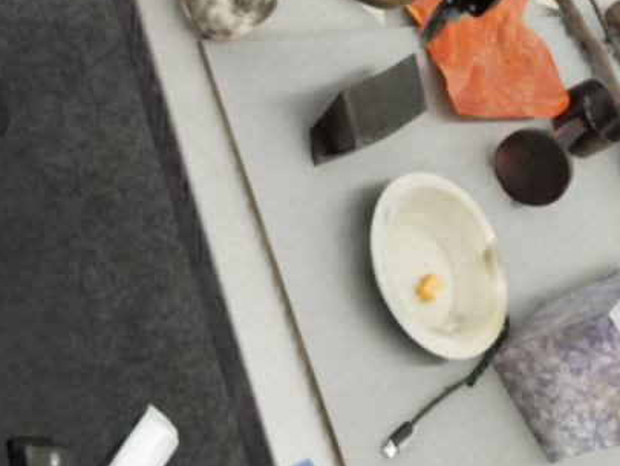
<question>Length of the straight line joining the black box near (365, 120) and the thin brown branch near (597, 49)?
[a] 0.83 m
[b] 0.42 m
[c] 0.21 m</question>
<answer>b</answer>
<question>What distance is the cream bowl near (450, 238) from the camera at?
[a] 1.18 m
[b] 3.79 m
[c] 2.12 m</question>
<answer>a</answer>
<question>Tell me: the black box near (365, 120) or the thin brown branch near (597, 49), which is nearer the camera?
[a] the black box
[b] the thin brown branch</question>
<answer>a</answer>
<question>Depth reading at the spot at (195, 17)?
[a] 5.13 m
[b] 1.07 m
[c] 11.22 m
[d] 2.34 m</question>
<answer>b</answer>
